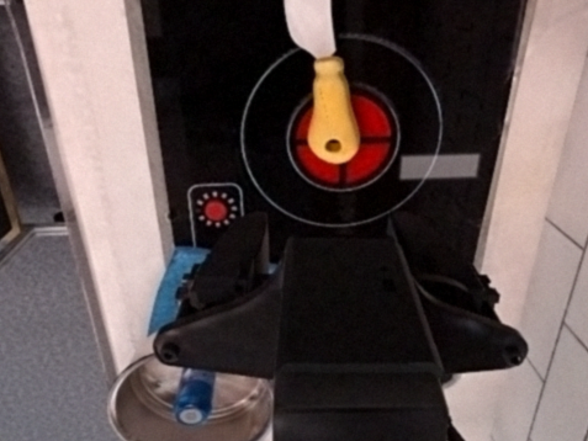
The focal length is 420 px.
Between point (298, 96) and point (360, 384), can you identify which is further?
point (298, 96)

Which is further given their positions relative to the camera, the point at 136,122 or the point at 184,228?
the point at 184,228

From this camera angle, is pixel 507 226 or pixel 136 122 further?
pixel 507 226

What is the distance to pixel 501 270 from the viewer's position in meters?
0.276

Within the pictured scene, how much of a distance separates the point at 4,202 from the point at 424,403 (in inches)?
37.77

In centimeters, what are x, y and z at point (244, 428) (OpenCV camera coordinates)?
(-3.1, 13.2, 29.4)

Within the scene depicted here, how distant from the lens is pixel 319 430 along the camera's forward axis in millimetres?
69

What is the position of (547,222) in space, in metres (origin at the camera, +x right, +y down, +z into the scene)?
(0.157, 0.000, 0.256)

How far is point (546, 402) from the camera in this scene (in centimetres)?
27.7

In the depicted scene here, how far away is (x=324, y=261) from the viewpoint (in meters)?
0.094

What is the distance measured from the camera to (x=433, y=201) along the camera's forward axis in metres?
0.243

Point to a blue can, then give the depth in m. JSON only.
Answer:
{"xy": [191, 394], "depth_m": 0.254}

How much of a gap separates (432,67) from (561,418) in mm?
223

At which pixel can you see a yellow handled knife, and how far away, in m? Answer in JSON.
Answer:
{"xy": [326, 122], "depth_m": 0.199}

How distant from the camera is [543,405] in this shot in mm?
281

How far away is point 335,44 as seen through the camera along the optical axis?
19.7cm

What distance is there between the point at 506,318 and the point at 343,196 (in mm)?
155

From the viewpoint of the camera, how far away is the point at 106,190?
0.234m

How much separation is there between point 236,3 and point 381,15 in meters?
0.069
